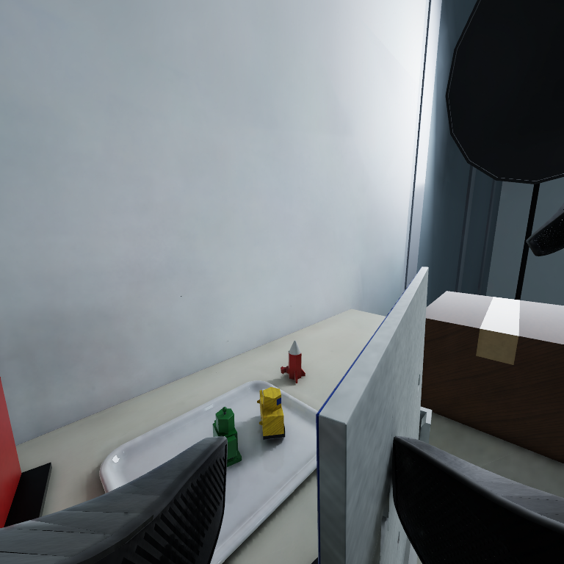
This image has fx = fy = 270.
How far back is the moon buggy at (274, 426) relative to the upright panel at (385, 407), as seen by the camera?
By about 0.284 m.
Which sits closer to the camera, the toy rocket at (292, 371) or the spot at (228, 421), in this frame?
Pretty sure it's the spot at (228, 421).
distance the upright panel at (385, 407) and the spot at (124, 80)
About 0.529 m, straight-line.
